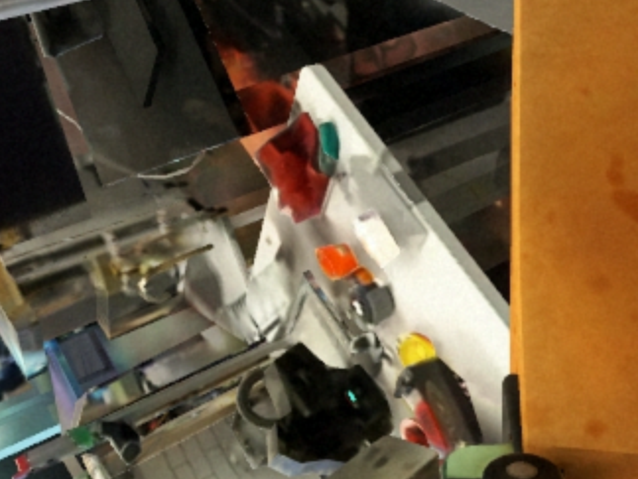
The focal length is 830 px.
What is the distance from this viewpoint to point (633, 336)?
120 millimetres

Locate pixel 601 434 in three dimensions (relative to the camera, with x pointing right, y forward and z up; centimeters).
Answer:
(4.1, 11.7, -2.8)

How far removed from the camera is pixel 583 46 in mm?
132

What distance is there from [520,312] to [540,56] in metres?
0.04

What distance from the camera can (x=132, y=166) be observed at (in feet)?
5.36

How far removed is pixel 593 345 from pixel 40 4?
9.96 inches

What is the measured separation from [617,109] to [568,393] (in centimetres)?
4.5

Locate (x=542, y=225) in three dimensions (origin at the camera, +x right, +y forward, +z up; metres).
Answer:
(0.035, 0.126, 0.002)

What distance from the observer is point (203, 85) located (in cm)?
122.5

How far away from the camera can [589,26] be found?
0.13m

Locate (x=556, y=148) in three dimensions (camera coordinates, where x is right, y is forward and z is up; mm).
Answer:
(37, 129, 14)

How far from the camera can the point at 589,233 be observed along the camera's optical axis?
125 mm

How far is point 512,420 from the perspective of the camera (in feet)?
0.46

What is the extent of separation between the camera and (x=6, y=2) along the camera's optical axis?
0.30 meters

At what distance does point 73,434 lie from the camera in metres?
1.33
